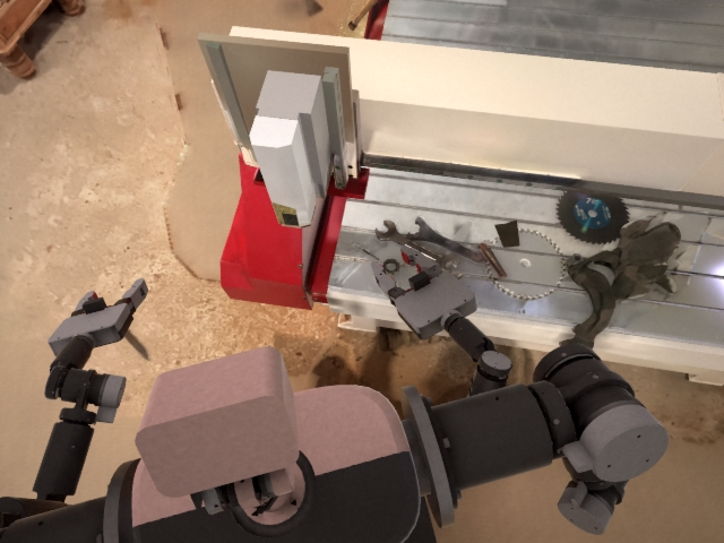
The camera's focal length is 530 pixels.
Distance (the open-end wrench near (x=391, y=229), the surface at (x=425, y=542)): 93 centimetres
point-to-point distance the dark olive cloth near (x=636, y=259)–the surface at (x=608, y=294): 11 centimetres
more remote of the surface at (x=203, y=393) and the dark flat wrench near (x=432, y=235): the dark flat wrench near (x=432, y=235)
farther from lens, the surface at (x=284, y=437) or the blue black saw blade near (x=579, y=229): the blue black saw blade near (x=579, y=229)
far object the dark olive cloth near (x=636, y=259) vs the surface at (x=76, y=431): the dark olive cloth near (x=636, y=259)
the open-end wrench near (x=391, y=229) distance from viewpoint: 138 centimetres
